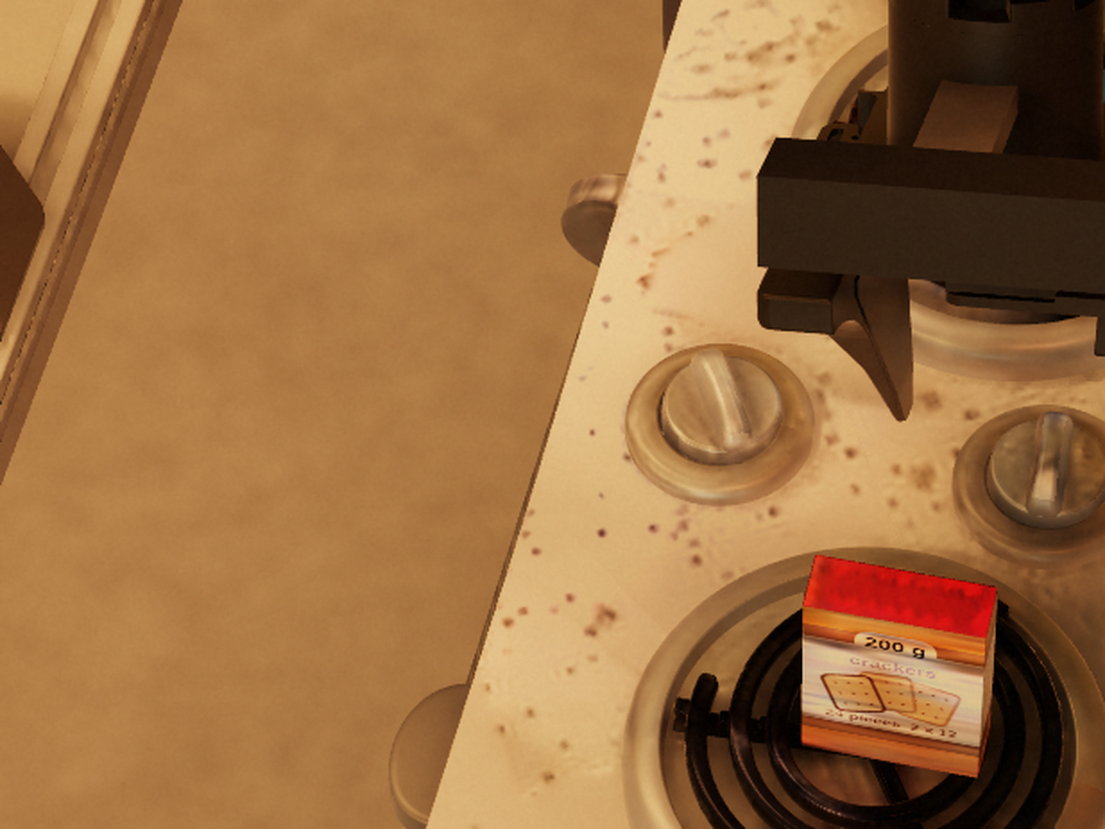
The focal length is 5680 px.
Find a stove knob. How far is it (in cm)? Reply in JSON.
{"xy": [1073, 473], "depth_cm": 160.1}
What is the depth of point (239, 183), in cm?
242.9
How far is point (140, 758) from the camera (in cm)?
225.7
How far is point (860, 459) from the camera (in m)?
1.62
